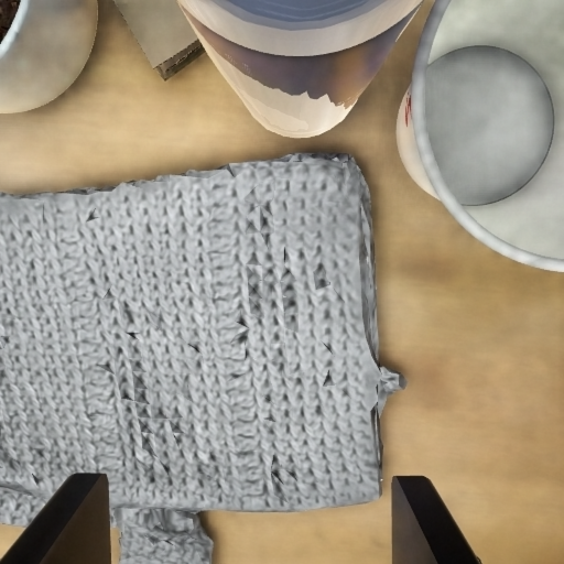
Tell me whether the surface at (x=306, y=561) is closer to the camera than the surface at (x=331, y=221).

no

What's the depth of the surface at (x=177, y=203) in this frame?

203mm

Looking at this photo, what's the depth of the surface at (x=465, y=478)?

229mm

